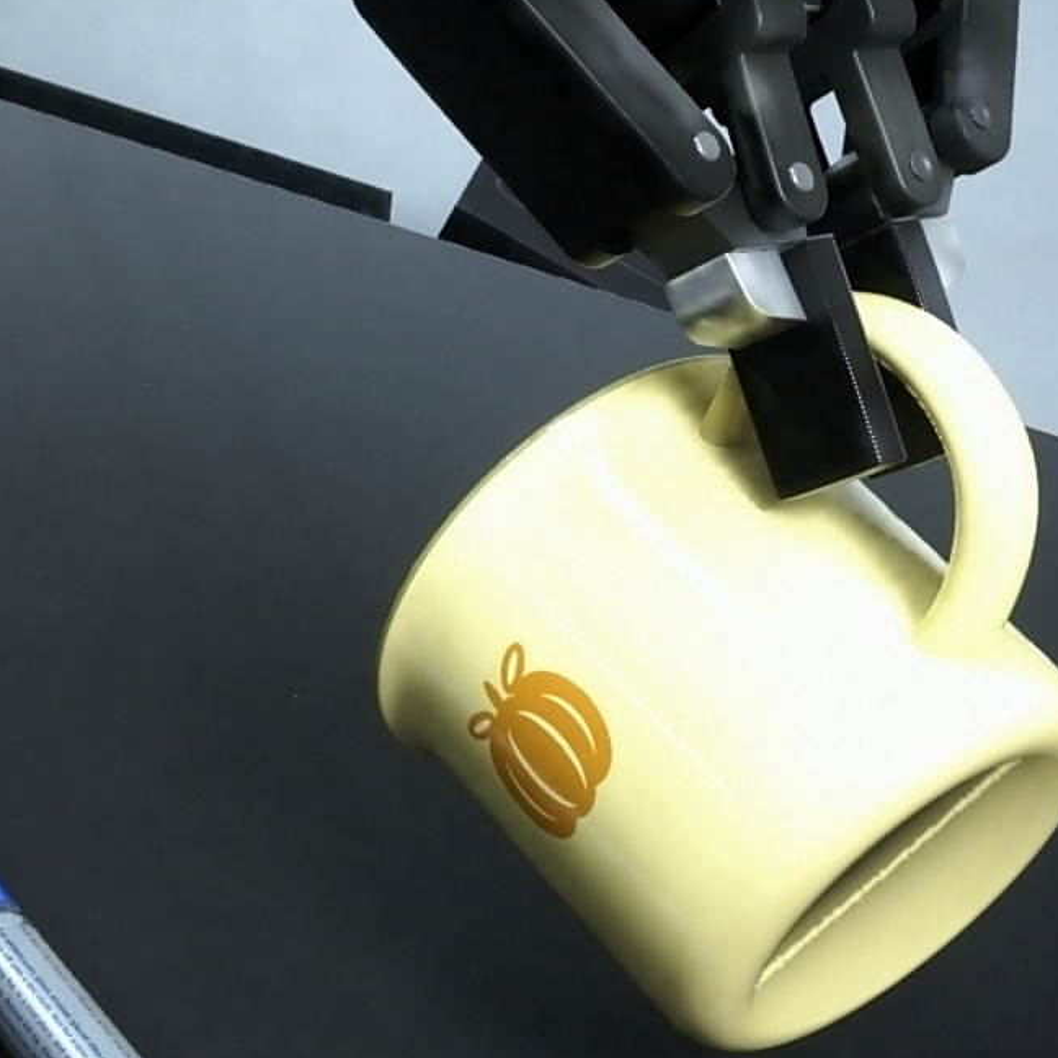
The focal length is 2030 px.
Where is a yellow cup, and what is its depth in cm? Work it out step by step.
Position in the image: (902, 751)
Opposite edges: (542, 877), (1020, 418)
Size in pixels = √((1020 − 542)² + (877 − 418)²) = 663 px
Physical size ≈ 10.5 cm
Distance from the camera = focal length × physical size ÷ size in pixels = 2030 × 10.5 ÷ 663 = 32.1 cm
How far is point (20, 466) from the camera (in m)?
0.613
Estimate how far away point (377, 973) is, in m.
0.402
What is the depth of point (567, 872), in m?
0.339
